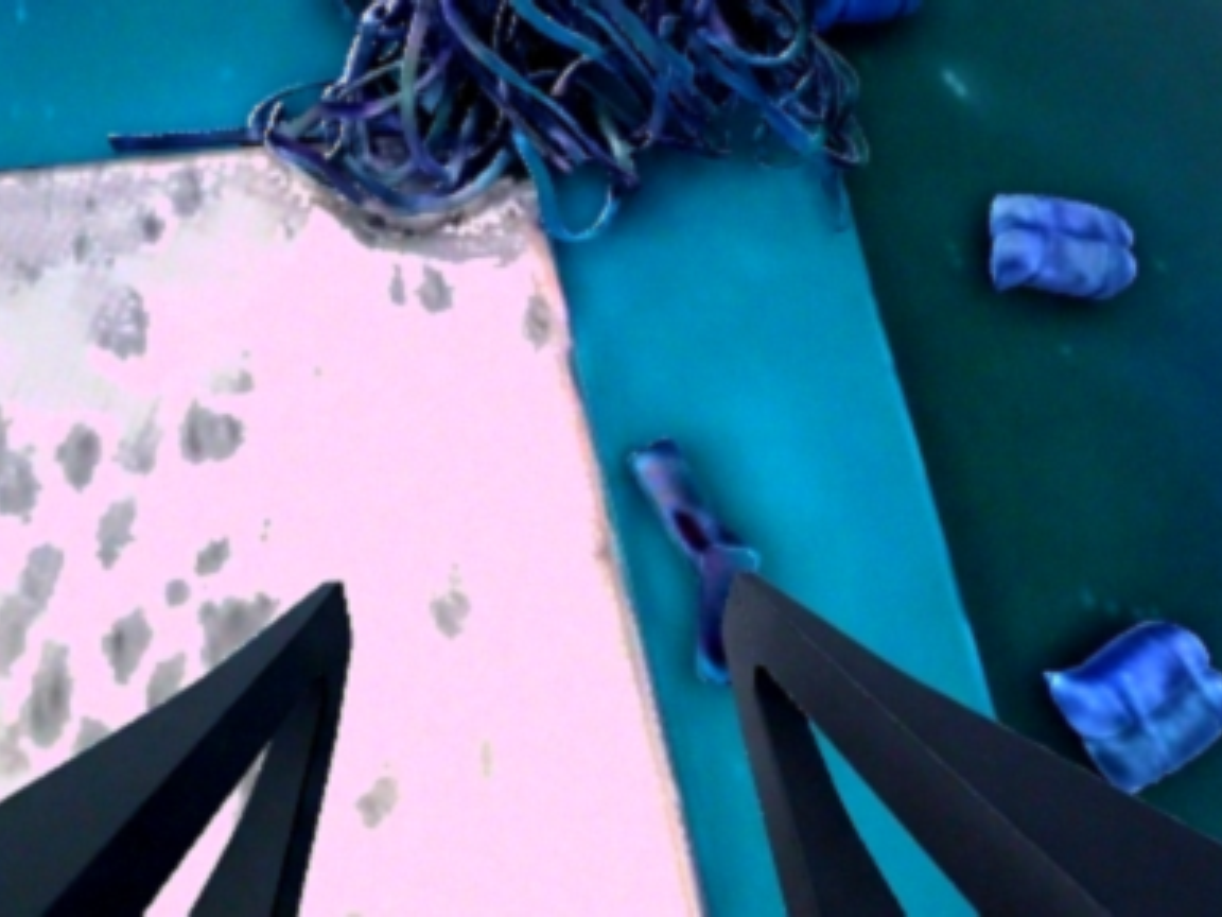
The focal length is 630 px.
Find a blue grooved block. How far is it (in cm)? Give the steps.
Pixel: (1134, 676)
Opposite edges: (1082, 739), (1209, 657)
Size in the image = √((1209 - 1082)² + (739 - 657)²) = 151 px
True size ≈ 4.6 cm
Distance = focal length · true size / size in the image = 630 · 4.6 / 151 = 19.2 cm
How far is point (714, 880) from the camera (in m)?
0.16
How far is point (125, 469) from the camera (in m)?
0.17
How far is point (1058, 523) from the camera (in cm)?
21.3
